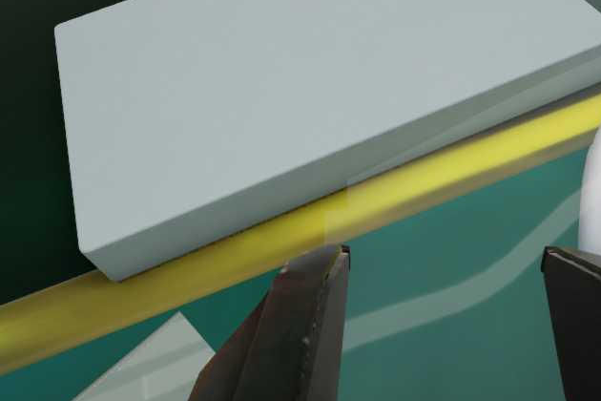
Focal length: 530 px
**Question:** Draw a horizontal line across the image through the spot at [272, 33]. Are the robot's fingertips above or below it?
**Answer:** Below.

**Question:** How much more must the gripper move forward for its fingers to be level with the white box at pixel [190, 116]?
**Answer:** 9.4 cm.

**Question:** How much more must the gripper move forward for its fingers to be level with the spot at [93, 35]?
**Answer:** 14.7 cm.

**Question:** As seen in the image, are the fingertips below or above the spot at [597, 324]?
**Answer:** Above.

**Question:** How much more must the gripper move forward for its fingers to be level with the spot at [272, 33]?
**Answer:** 13.4 cm.

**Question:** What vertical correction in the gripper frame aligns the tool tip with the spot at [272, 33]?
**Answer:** Up: 1.9 cm.

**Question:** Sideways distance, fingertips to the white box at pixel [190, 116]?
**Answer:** Left: 8.8 cm.

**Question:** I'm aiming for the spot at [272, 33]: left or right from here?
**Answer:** Left.

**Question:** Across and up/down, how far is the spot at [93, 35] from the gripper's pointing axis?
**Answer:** Left: 14.8 cm; up: 1.5 cm.

